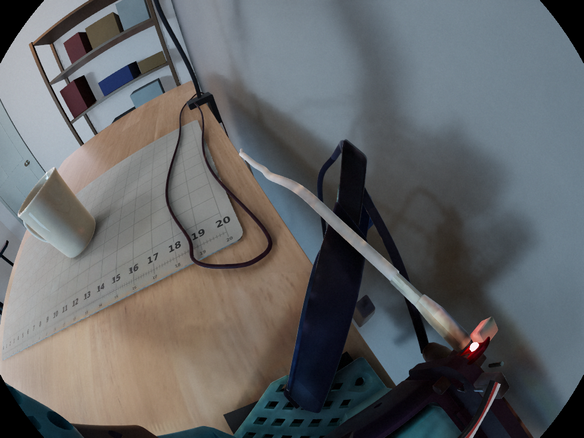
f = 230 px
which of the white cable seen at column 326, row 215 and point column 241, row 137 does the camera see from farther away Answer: point column 241, row 137
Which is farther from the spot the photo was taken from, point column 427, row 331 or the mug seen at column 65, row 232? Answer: point column 427, row 331
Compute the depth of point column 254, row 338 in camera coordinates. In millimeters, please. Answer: around 130 mm
